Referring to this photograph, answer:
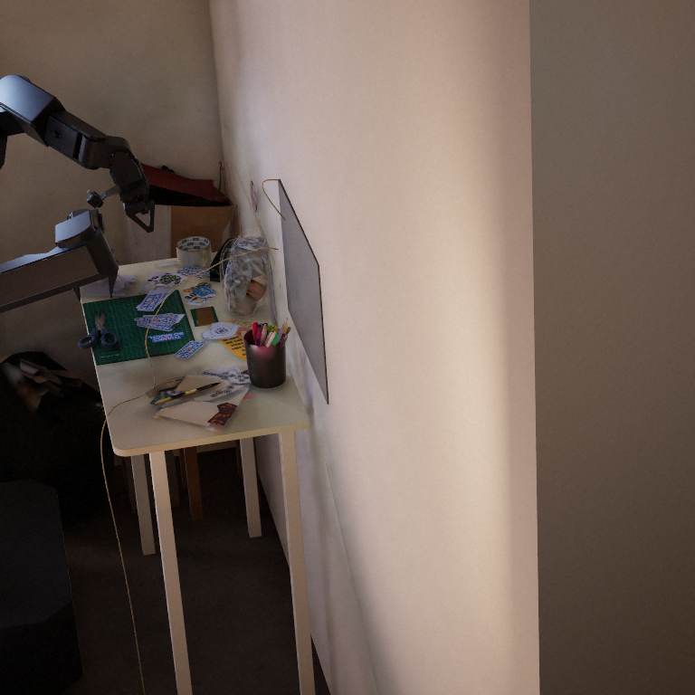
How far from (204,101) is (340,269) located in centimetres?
163.7

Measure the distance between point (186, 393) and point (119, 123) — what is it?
106.3 cm

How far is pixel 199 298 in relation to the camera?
4724mm

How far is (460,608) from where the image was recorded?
299.8 centimetres

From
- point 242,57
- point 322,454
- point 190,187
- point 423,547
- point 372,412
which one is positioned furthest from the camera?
point 190,187

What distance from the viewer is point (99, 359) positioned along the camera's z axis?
14.735 feet

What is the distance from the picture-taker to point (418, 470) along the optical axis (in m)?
3.161

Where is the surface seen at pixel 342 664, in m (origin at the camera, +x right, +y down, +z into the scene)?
(-0.010, 0.667, 4.370)

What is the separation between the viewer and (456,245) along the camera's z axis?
266.2cm

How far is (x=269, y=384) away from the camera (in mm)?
4332

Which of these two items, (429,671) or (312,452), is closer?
(429,671)

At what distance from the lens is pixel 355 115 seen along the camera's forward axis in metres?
3.246

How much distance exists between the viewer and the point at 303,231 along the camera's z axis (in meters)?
3.991

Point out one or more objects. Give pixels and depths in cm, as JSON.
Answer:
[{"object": "large clear tape roll", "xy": [194, 248], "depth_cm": 492.3}, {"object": "dark grey pen cup", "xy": [265, 362], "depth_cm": 430.5}, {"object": "green cutting mat", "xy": [122, 311], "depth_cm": 468.5}]

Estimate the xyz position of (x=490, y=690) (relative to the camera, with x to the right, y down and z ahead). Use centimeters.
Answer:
(19.7, 47.4, 287.3)

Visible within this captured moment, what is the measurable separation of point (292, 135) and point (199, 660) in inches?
56.06

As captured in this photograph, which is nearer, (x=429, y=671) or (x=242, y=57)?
(x=429, y=671)

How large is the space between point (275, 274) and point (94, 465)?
948mm
